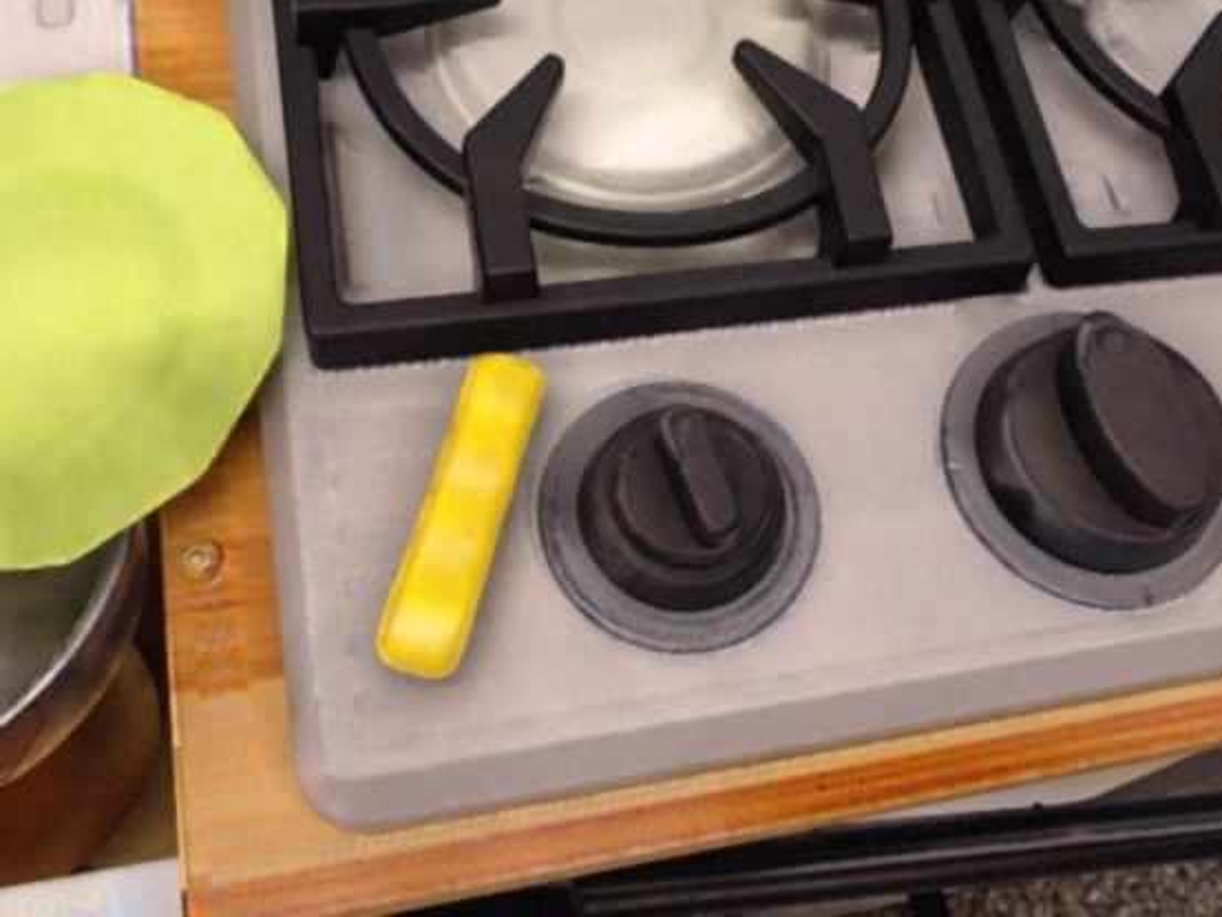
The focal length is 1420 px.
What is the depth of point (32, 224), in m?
0.266
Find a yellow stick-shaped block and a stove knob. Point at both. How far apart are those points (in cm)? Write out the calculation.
Yellow stick-shaped block: pixel (423, 635), depth: about 21.7 cm
Stove knob: pixel (1103, 427), depth: about 24.2 cm
Difference across the image: about 11.6 cm
Depth difference = 24.2 - 21.7 = 2.5 cm
Total distance = sqrt(difference across the image^2 + depth difference^2) = sqrt(11.6^2 + 2.5^2) = 11.9 cm
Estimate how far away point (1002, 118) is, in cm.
28.9
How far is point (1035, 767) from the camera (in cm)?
24.9
